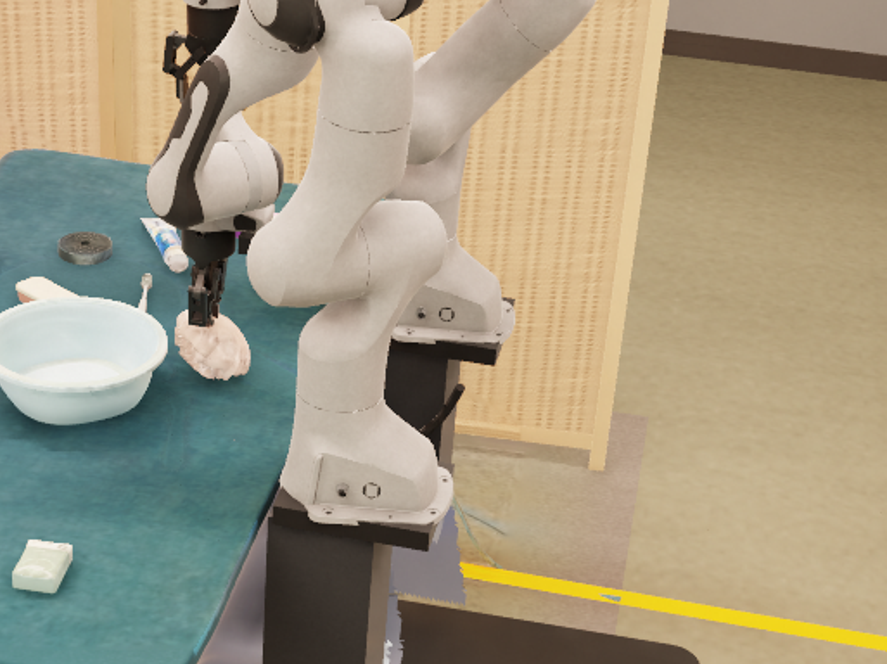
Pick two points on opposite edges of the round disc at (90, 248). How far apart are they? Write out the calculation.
Actual span ≈ 8.3 cm
Edge pixels: (59, 248), (111, 248)
Apparent span = 111 - 59 = 52 px
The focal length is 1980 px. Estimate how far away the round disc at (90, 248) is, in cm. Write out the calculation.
Distance = focal length · actual span / apparent span = 1980 · 8.3 / 52 = 316.0 cm
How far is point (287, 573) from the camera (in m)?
2.579
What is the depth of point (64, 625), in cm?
232.0
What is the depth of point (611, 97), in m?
3.699
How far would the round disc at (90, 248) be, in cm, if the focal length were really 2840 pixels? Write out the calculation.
Distance = focal length · actual span / apparent span = 2840 · 8.3 / 52 = 453.3 cm
